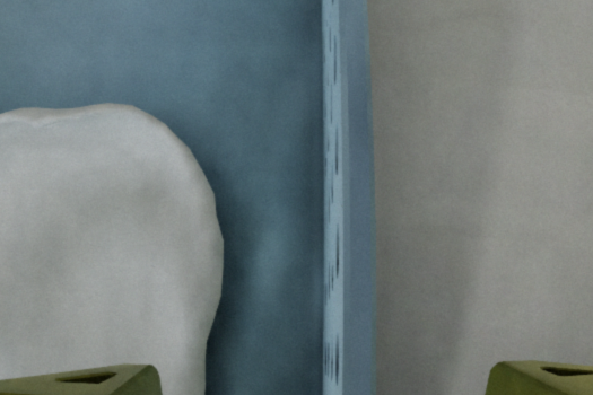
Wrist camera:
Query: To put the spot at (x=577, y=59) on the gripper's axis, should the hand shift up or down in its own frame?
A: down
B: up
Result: B
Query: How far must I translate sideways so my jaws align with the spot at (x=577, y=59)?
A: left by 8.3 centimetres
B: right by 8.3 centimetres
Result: B
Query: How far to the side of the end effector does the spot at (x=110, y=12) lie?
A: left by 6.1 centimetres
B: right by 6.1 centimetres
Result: A
